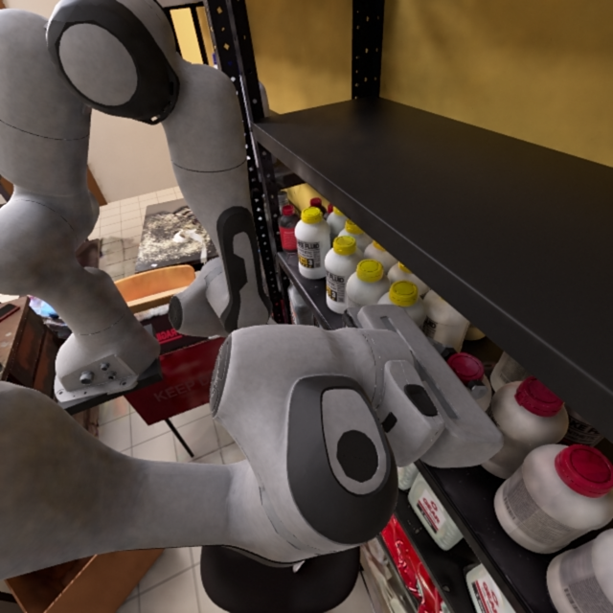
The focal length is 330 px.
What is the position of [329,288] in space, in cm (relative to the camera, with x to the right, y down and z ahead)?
(4.5, -3.6, 67.4)

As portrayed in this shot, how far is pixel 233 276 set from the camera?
54.4 centimetres

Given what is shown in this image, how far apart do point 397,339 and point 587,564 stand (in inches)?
10.45

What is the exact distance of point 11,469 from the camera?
0.543 ft

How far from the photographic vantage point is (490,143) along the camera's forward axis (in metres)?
0.49

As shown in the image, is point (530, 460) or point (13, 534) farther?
point (530, 460)

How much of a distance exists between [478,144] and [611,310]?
0.35 metres

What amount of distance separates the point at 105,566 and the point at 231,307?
3.855ft

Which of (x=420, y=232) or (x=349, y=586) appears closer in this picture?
(x=420, y=232)

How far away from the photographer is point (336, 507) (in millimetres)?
204

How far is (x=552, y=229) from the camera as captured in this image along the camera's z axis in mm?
317

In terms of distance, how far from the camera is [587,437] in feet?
1.32

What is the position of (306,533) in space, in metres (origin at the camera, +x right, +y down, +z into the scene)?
(0.000, 0.143, 0.210)

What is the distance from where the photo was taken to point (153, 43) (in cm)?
34.4

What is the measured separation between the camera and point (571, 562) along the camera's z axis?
33.3cm

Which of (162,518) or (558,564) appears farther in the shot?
(558,564)

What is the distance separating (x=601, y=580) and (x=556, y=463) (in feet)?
0.30
